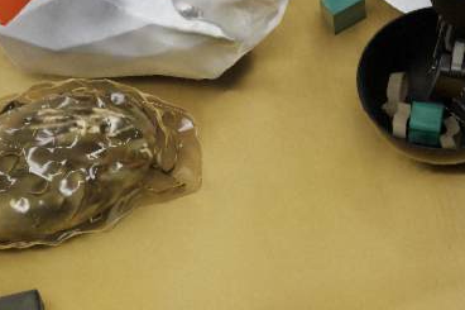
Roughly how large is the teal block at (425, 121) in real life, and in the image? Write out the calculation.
Actual size ≈ 4.0 cm
Edge pixels: (423, 143), (428, 103)
Apparent size = √((428 − 423)² + (143 − 103)²) = 40 px
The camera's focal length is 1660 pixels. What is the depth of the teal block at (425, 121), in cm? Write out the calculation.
Depth = focal length × actual size / apparent size = 1660 × 4.0 / 40 = 166.0 cm
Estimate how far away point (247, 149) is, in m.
1.657
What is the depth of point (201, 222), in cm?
161.8
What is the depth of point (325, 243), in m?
1.594
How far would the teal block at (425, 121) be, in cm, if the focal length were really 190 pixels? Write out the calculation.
Depth = focal length × actual size / apparent size = 190 × 4.0 / 40 = 19.0 cm
